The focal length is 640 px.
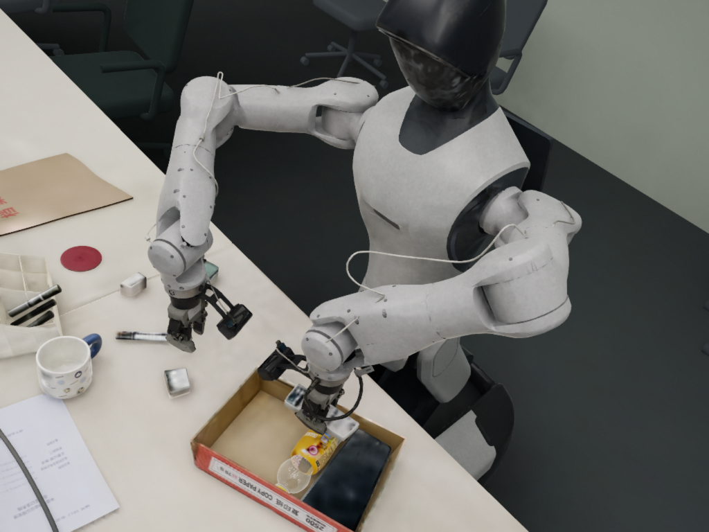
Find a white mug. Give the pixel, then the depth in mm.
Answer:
(69, 365), 1307 mm

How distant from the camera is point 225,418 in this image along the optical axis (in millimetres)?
1256

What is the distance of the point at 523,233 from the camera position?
910 mm

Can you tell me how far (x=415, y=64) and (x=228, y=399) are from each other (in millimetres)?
709

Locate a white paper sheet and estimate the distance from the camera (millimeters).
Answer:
[82, 497], 1111 millimeters

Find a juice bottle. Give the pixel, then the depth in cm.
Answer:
(294, 480), 116.4 cm

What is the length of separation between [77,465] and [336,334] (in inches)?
22.40

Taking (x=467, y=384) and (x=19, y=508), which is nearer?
(x=19, y=508)

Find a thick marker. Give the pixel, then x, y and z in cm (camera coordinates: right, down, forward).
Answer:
[14, 312], at (-70.0, 9.5, 132.6)

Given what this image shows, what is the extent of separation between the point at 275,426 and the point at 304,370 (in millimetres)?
262

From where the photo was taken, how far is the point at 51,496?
1102 mm

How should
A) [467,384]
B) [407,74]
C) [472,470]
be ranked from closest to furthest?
[407,74]
[472,470]
[467,384]

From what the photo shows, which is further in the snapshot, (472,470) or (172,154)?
(472,470)

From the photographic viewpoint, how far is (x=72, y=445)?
1.183 m

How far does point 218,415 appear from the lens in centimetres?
122.7

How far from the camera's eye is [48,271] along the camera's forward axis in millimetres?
1425

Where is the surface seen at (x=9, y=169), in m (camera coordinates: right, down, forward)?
(-0.931, -0.260, 1.738)

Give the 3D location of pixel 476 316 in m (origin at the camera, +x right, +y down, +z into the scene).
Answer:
(0.161, 0.066, 0.852)

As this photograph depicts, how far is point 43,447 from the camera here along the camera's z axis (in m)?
1.169

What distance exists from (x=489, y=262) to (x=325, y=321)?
0.275 m

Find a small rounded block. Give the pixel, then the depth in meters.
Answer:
(178,386), 1.301 meters

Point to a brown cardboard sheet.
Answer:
(82, 192)

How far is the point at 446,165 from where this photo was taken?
1.113 metres
